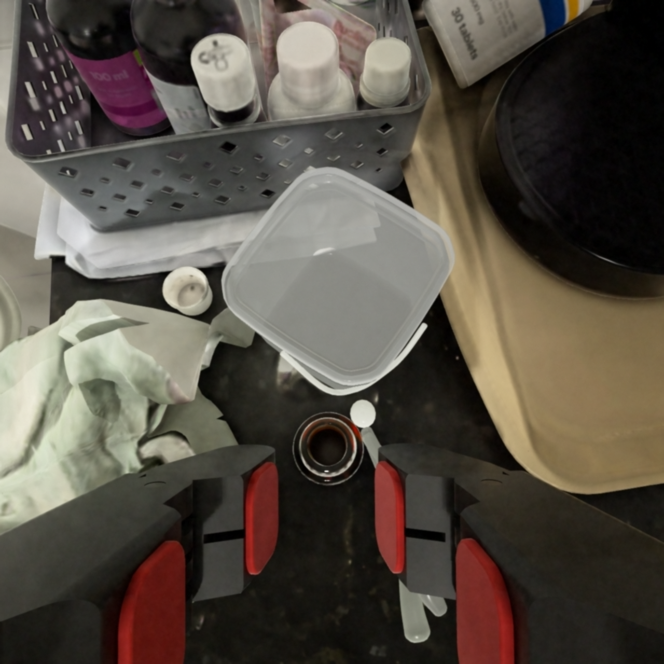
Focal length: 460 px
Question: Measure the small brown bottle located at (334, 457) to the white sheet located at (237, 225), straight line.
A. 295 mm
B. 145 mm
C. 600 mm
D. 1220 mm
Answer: B.

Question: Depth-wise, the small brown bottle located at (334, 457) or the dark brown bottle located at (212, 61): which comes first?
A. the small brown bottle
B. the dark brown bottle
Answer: B.

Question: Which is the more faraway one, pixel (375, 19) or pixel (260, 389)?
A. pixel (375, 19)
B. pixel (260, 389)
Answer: A.

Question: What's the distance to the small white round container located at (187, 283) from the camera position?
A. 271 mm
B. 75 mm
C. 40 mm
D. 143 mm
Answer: A.

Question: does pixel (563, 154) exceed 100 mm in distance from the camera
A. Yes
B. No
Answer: A.

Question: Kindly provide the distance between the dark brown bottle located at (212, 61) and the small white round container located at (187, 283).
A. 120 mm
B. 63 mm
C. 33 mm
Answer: A.

